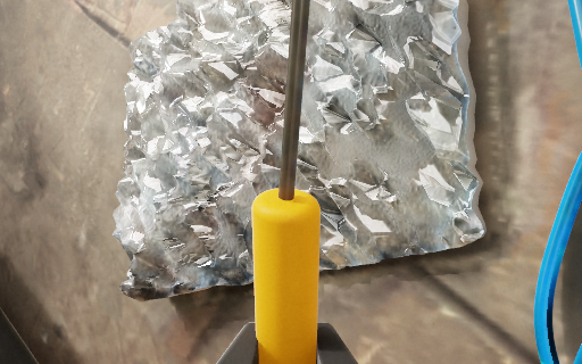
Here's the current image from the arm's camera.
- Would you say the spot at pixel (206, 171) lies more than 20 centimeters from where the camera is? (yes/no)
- Yes.
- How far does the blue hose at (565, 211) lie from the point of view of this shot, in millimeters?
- Around 301 millimeters.
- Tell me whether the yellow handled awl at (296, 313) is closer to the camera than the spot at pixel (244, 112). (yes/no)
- Yes.
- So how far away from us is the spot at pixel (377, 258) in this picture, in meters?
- Around 0.359 meters.
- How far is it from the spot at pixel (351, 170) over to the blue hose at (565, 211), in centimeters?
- Around 12.3 centimeters.
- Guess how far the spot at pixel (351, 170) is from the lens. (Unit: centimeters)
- Around 35.1 centimeters.
